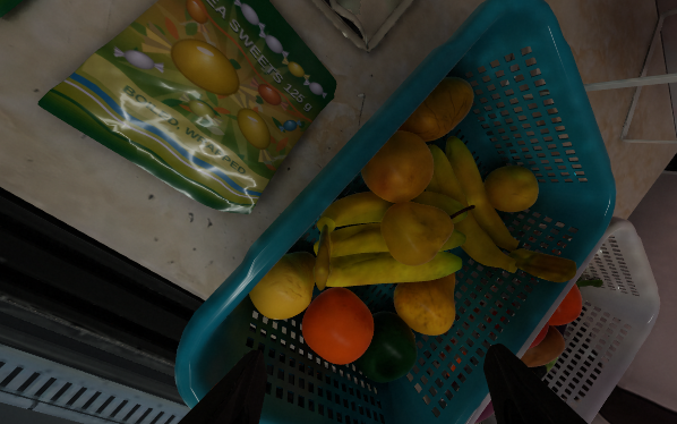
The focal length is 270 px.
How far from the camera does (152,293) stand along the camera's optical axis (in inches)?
10.25

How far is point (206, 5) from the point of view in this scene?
191mm

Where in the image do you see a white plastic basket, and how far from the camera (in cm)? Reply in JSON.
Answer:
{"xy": [648, 300], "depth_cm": 33.9}

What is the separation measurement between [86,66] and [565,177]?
0.414 meters

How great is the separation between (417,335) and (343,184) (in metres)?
0.246

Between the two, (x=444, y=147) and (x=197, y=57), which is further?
(x=444, y=147)

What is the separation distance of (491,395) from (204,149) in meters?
0.219

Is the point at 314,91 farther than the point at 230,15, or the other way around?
the point at 314,91

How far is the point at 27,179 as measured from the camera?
209 mm

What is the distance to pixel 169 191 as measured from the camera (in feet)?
0.760

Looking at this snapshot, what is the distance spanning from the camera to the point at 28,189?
21.1 centimetres

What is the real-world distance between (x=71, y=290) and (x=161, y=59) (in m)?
0.186

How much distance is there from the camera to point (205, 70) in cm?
19.4

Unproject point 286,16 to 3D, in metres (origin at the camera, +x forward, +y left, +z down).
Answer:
(0.215, 0.038, -0.162)

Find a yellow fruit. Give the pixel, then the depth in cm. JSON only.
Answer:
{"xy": [400, 228], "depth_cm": 20.9}

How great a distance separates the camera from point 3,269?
0.751ft

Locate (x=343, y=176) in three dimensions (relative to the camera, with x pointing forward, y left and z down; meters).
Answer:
(0.154, -0.006, -0.022)

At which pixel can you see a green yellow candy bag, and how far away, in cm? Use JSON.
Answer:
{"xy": [222, 76], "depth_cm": 19.7}

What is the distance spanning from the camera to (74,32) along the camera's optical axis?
7.52 inches

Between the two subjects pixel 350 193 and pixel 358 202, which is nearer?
pixel 358 202
